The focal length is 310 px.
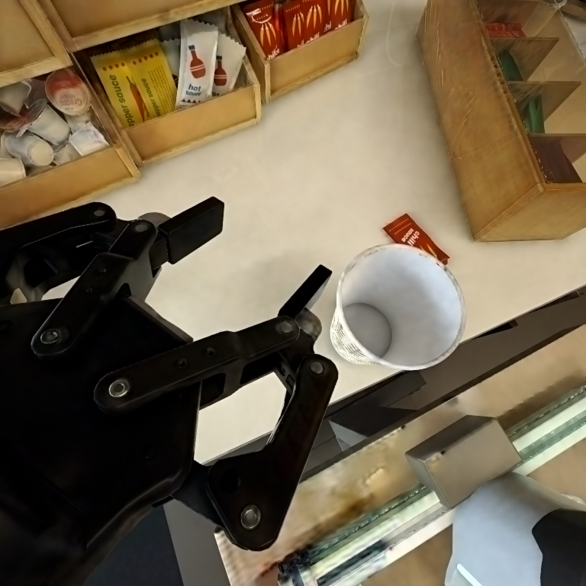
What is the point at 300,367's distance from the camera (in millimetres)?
108

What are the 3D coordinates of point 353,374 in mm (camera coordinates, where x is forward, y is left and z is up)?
(300, -60, -80)

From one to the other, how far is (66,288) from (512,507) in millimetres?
498

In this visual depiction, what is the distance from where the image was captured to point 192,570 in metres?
0.934

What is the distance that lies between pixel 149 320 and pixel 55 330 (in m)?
0.026

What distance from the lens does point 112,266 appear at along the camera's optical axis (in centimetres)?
10.9

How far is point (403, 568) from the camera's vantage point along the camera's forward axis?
0.364m

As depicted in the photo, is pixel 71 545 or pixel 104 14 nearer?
pixel 71 545

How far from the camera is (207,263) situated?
328 millimetres

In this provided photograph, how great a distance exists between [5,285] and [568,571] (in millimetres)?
386

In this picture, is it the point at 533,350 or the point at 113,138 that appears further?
the point at 533,350

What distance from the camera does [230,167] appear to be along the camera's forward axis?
369 millimetres

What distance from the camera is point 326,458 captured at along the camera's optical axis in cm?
105.2

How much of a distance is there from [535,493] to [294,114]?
0.513 metres

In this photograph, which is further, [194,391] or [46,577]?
[194,391]

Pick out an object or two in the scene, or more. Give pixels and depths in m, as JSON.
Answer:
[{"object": "sealed creamer", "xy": [11, 143], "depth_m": 0.294}, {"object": "white hot sauce packet", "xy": [197, 56], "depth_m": 0.303}, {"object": "wooden condiment organizer", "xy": [171, 134], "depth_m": 0.345}, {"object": "yellow pepper sauce packet", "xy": [160, 79], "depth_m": 0.313}]

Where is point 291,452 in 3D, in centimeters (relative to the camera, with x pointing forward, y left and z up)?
(9.0, 0.0, -4.7)

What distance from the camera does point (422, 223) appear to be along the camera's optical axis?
1.179 feet
